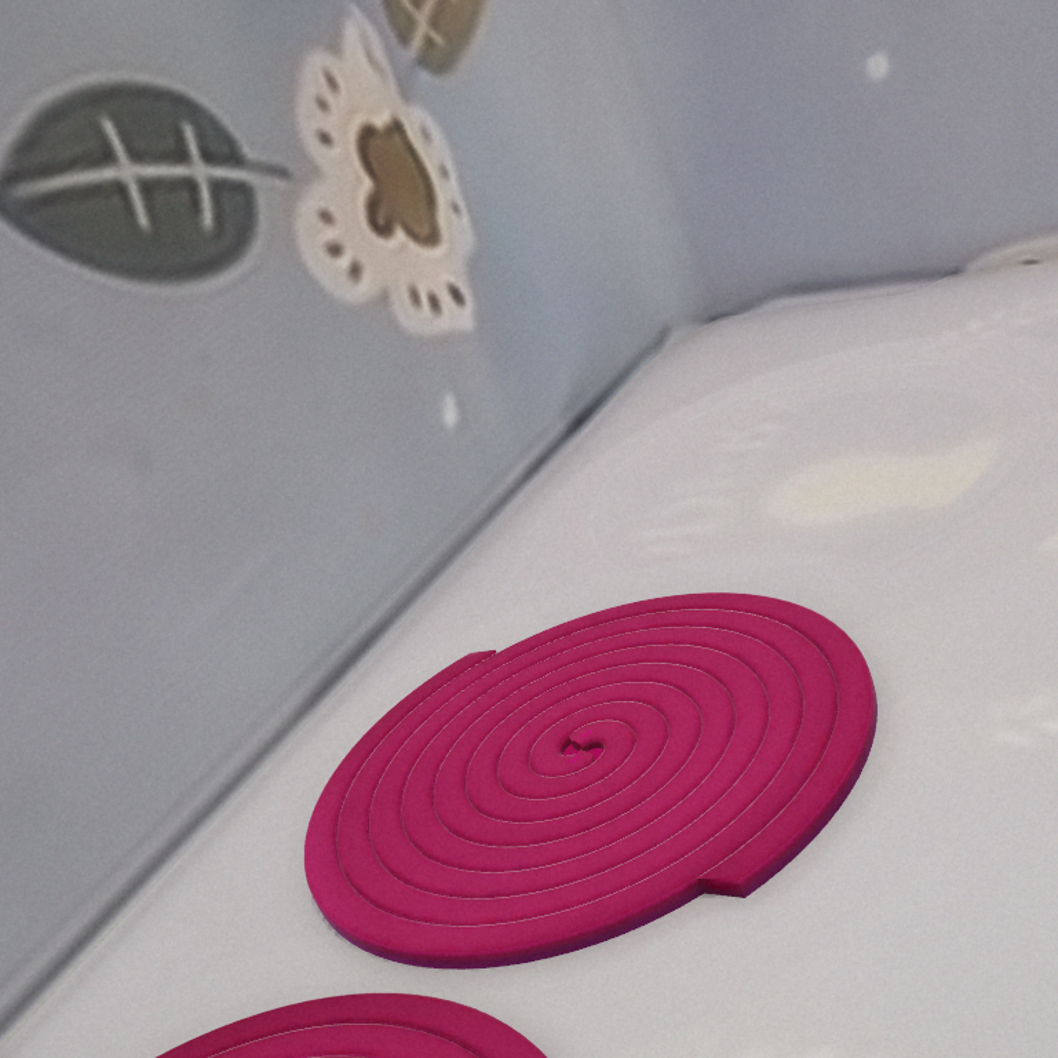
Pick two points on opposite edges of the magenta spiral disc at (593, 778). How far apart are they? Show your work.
Physical span: about 12.4 cm
Edges: (304, 869), (875, 690)
Span in pixels = sqrt((875 - 304)^2 + (869 - 690)^2) = 598 px
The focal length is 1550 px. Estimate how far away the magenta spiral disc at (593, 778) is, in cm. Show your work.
Distance = focal length * physical span / span in pixels = 1550 * 12.4 / 598 = 32.1 cm
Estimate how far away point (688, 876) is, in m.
0.281
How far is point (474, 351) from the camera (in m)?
0.461
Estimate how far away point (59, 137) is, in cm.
33.4
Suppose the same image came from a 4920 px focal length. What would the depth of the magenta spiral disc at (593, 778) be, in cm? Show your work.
Distance = focal length * physical span / span in pixels = 4920 * 12.4 / 598 = 102.0 cm
